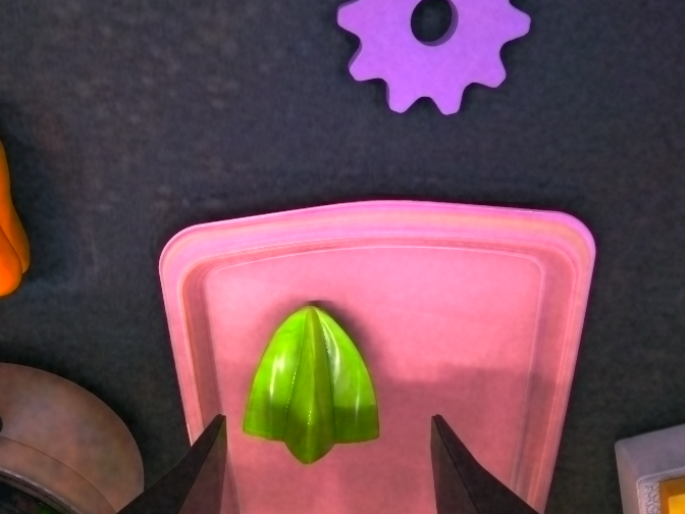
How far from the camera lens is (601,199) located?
197mm

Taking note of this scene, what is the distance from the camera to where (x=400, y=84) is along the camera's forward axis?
167mm

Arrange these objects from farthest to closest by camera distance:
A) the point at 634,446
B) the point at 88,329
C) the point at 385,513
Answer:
the point at 385,513, the point at 634,446, the point at 88,329

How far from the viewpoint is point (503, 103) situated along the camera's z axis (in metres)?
0.181

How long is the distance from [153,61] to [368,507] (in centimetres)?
21.1

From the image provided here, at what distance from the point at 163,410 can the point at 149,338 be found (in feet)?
0.122

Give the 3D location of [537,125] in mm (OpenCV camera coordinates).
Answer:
(63, -42, 184)

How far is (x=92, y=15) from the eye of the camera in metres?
0.164

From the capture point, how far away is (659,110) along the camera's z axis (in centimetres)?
18.3

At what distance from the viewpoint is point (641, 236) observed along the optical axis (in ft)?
0.671

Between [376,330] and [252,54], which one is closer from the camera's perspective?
[252,54]

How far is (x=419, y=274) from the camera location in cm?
20.6

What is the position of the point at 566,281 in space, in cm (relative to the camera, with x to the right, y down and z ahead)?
(7.8, 0.9, 20.1)

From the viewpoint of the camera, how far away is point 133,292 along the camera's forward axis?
0.685 ft

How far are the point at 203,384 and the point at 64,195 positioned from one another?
8.6 centimetres

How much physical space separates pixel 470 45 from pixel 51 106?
0.129 metres

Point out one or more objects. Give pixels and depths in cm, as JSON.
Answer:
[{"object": "green vegetable", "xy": [327, 378], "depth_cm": 19.3}, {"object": "purple toy gear", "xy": [470, 56], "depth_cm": 16.4}]

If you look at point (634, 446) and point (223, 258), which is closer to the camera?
point (223, 258)
